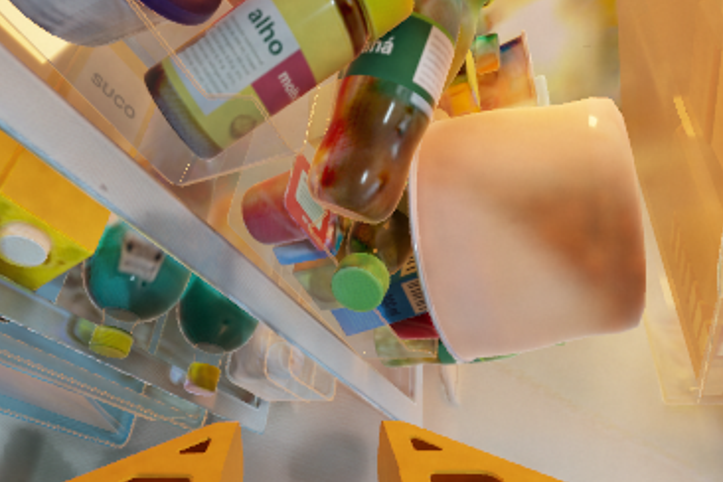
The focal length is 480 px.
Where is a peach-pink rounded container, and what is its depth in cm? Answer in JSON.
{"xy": [542, 228], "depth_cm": 23.4}
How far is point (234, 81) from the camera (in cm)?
20.4
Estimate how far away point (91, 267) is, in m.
0.376
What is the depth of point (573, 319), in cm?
25.2
